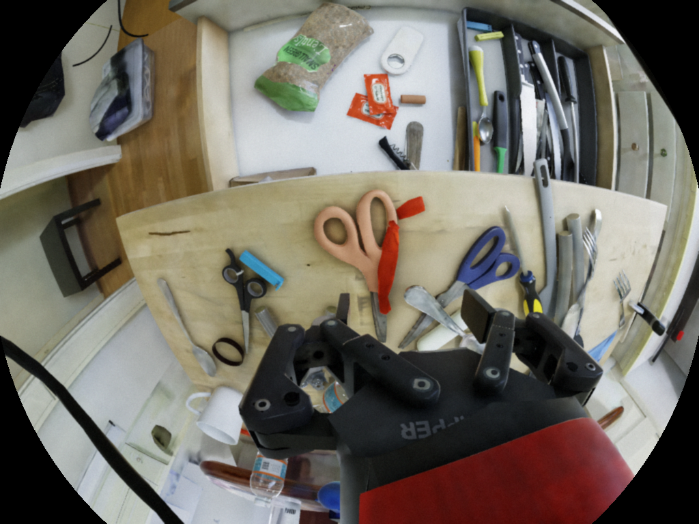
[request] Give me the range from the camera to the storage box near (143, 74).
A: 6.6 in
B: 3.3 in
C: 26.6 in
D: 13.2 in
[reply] C
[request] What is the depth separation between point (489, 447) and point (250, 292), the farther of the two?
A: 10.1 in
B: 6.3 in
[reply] A
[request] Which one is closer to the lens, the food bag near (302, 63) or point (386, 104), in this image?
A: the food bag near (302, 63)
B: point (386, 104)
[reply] A
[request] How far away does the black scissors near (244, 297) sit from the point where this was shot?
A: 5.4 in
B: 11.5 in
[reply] B
